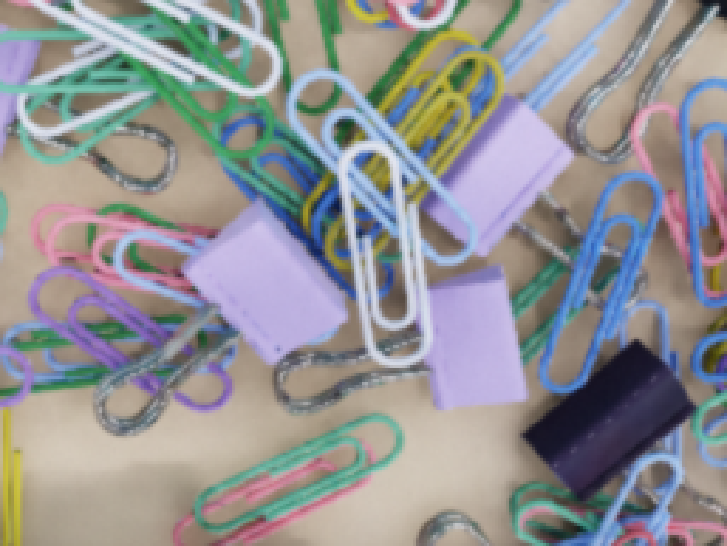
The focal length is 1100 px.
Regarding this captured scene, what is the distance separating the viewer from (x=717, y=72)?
0.140 metres

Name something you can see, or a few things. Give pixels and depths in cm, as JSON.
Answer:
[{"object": "purple binder clip", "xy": [490, 168], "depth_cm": 12.9}]

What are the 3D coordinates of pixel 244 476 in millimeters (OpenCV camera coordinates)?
(-15, 26, 138)

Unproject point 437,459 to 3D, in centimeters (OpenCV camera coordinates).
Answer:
(0.9, 2.5, 14.8)

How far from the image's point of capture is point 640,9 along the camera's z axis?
136 millimetres

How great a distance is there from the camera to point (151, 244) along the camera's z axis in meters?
0.124

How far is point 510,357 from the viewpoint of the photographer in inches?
5.36

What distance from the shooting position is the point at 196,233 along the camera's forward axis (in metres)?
0.128

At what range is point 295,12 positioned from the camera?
126 mm

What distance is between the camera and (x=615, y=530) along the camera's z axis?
143 mm

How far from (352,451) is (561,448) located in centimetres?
2.6

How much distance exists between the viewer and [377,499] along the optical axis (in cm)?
14.8
